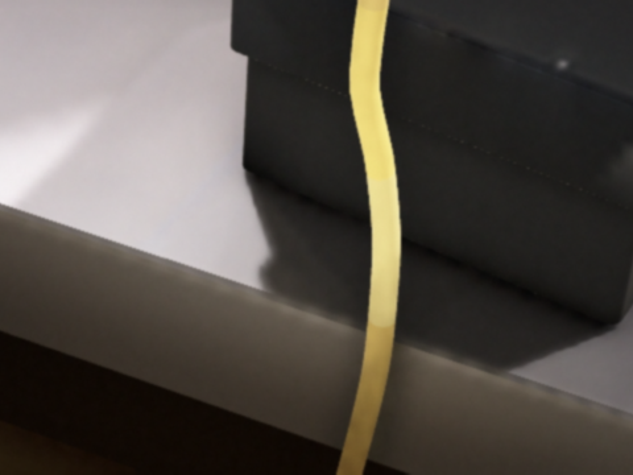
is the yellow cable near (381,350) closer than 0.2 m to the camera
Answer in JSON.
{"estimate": false}

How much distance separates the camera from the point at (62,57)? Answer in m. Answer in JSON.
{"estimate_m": 0.537}

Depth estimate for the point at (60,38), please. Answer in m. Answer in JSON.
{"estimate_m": 0.542}

